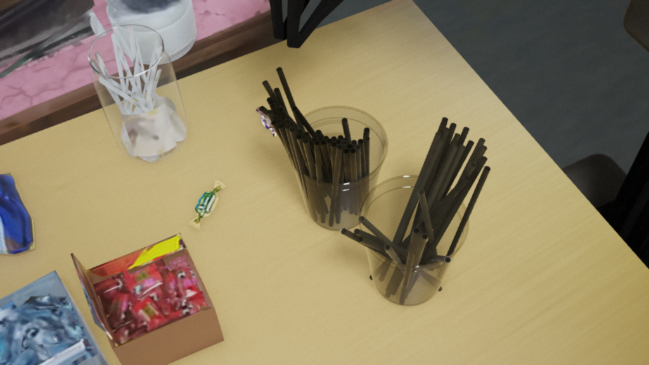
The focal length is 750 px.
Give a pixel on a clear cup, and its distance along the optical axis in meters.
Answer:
(393, 289), 0.787 meters

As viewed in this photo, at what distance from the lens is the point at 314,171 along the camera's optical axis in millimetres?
771

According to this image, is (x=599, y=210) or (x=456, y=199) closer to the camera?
(x=456, y=199)

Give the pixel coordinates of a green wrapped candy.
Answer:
[211, 197]

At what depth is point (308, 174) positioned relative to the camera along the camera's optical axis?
815 mm

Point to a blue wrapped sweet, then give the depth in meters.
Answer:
(40,338), 0.739 meters

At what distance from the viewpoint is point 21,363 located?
72.6 cm

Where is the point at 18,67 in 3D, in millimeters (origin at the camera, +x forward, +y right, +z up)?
(1055, -429, 161)

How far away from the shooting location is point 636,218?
129.4 cm

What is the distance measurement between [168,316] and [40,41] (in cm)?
48.7

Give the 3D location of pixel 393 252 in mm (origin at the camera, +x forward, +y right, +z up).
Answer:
(677, 62, -63)

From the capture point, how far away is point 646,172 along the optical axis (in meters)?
1.234

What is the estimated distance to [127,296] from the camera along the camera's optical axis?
0.780 metres

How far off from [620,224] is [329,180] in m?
0.747

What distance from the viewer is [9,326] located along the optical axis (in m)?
0.747

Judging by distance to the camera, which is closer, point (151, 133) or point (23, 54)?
point (151, 133)

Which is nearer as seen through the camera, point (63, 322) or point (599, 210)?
point (63, 322)

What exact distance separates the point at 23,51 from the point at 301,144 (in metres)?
0.509

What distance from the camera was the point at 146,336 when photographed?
73.2cm

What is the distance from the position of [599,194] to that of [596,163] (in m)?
0.081

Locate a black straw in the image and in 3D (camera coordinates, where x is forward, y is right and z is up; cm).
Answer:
[286,92], at (79.2, -4.0, 9.5)
